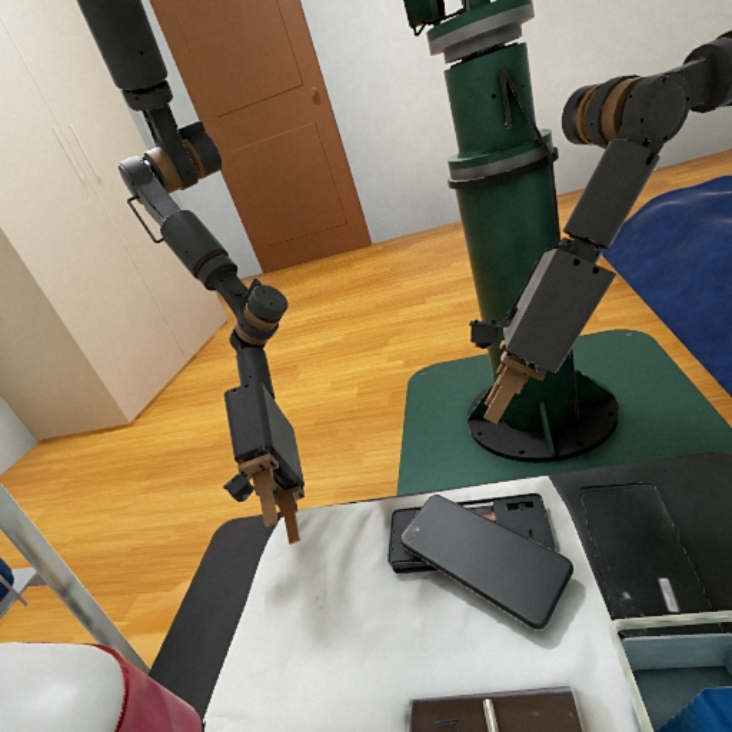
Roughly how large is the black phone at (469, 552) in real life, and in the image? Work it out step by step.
Real span ≈ 17.1 cm
Edge pixels: (410, 523), (560, 598)
Span in pixels = √((560 - 410)² + (598 - 523)²) = 168 px
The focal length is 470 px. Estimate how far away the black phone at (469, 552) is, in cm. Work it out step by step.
Distance = focal length × real span / span in pixels = 470 × 17.1 / 168 = 47.8 cm
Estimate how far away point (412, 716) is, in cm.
39.8
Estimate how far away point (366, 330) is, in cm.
200.5
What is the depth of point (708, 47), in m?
0.408
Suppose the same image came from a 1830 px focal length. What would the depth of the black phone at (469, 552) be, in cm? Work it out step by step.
Distance = focal length × real span / span in pixels = 1830 × 17.1 / 168 = 186.3 cm
